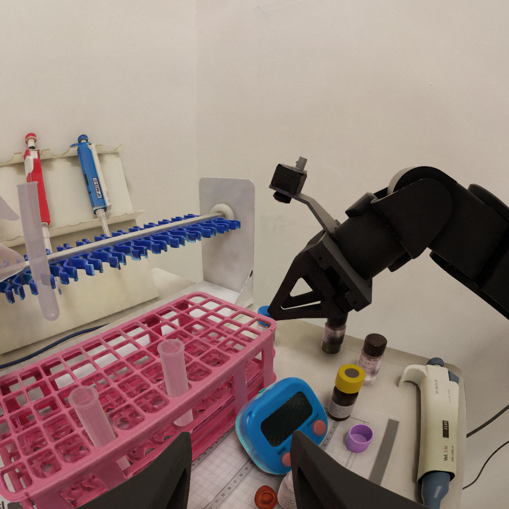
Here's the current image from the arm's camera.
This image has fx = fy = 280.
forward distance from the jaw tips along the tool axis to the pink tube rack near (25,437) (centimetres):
3.1
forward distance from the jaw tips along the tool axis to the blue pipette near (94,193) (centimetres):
27.3
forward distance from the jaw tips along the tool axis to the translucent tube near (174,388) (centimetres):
6.6
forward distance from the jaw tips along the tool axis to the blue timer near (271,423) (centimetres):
6.9
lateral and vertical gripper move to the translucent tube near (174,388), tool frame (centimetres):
4.0 left / 2.1 down
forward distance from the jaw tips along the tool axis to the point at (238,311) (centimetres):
17.1
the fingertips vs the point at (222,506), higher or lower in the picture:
higher
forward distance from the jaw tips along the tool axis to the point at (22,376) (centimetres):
6.4
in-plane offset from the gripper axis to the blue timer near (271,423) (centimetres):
2.3 right / 5.4 down
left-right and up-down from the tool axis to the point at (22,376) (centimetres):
16.7 left / 3.2 down
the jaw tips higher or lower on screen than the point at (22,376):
lower
